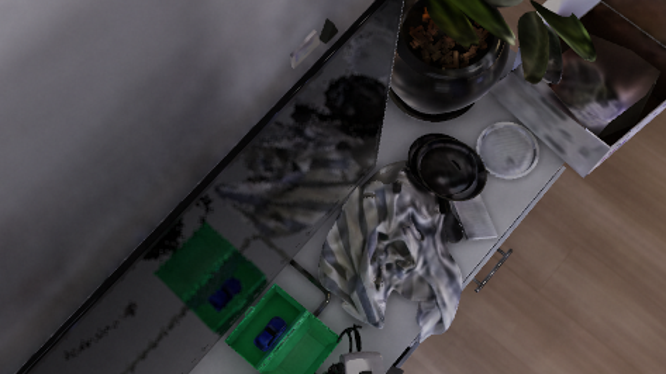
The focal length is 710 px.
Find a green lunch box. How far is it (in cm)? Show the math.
Location: (311, 332)
Opposite edges: (257, 369), (306, 310)
Apparent size = √((306 − 257)² + (369 − 310)²) = 77 px
Physical size ≈ 13.4 cm
Distance = focal length × physical size / apparent size = 710 × 13.4 / 77 = 123.6 cm
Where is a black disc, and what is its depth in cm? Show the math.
Location: (451, 169)
Opposite edges: (423, 135), (470, 199)
Apparent size = √((470 − 423)² + (199 − 135)²) = 79 px
Physical size ≈ 15.7 cm
Distance = focal length × physical size / apparent size = 710 × 15.7 / 79 = 141.1 cm
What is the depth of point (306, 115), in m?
0.84
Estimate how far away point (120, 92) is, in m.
1.07
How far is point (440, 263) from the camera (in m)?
1.29
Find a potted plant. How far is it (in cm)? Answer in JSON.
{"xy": [466, 56], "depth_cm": 125.2}
